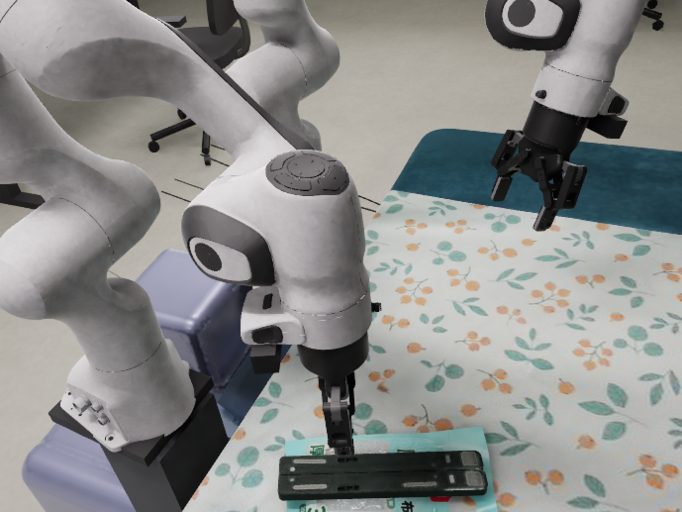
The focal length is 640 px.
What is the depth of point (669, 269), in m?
1.121
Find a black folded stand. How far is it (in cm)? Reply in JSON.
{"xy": [413, 466], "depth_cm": 84.8}
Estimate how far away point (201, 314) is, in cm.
114.3
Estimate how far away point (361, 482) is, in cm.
83.5
